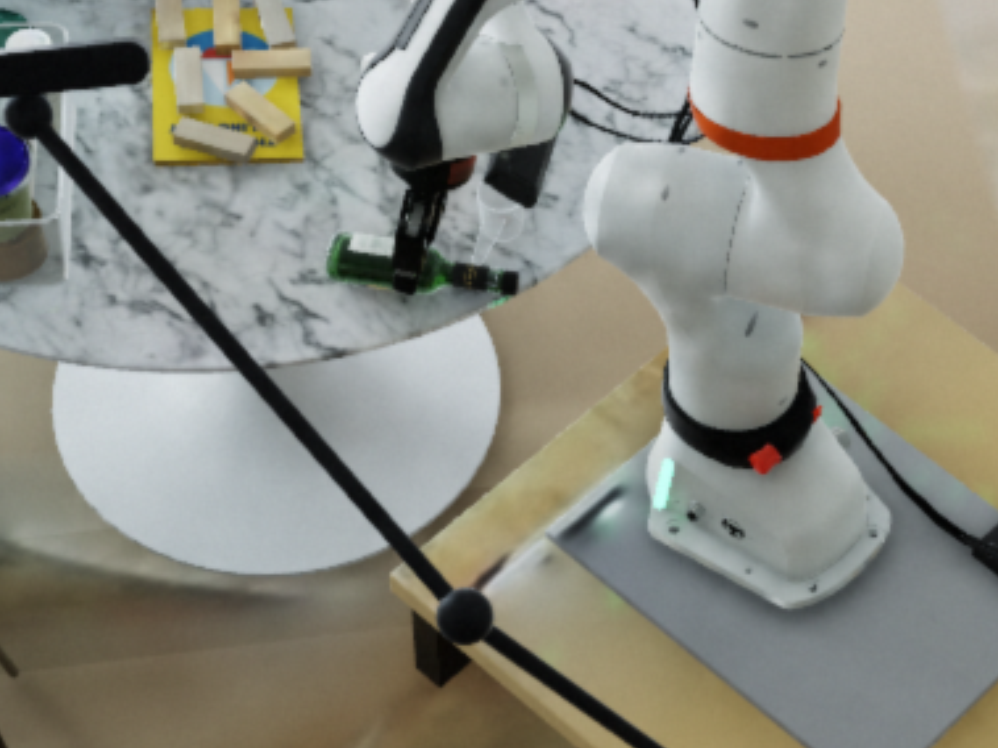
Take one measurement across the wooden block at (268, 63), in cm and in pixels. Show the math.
Actual size ~ 7.5 cm
Edges: (232, 65), (310, 62)
Apparent size = sqrt((310 - 232)**2 + (65 - 62)**2) = 78 px
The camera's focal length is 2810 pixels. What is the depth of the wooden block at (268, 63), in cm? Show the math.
Depth = focal length * actual size / apparent size = 2810 * 7.5 / 78 = 270.2 cm
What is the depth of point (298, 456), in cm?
335.1
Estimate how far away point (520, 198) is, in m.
2.463
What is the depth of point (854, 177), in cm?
217.7
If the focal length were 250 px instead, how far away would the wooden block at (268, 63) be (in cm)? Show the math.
Depth = focal length * actual size / apparent size = 250 * 7.5 / 78 = 24.0 cm
